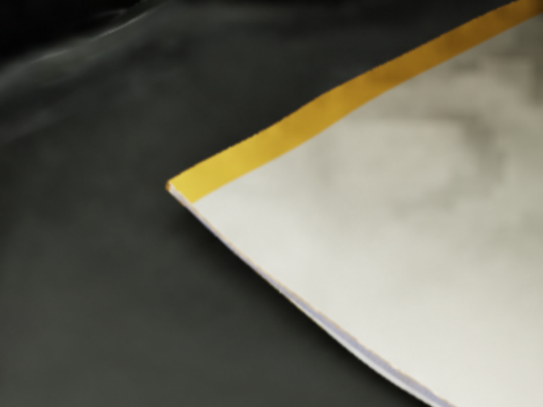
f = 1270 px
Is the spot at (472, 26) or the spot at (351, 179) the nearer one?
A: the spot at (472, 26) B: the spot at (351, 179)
B: the spot at (351, 179)
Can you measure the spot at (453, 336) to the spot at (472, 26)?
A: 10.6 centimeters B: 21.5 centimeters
A: 10.6 centimeters
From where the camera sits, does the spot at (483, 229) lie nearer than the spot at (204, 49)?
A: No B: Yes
B: Yes
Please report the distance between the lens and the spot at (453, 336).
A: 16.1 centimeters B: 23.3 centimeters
B: 23.3 centimeters
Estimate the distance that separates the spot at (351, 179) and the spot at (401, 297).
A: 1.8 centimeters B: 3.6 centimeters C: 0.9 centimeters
B: 3.6 centimeters
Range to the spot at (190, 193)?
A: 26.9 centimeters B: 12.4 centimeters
A: 26.9 centimeters
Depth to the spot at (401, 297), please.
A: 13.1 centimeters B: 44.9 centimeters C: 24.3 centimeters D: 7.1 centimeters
C: 24.3 centimeters
